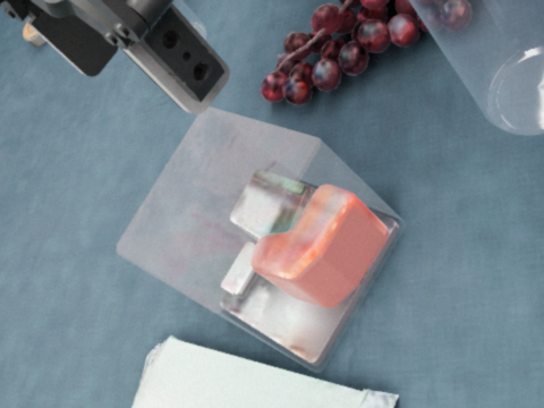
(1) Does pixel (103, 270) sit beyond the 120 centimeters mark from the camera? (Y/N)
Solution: N
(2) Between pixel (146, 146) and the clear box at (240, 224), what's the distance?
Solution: 23.6 centimeters
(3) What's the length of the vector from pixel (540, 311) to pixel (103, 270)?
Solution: 29.0 centimeters
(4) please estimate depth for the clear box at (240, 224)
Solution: 31.7 centimeters
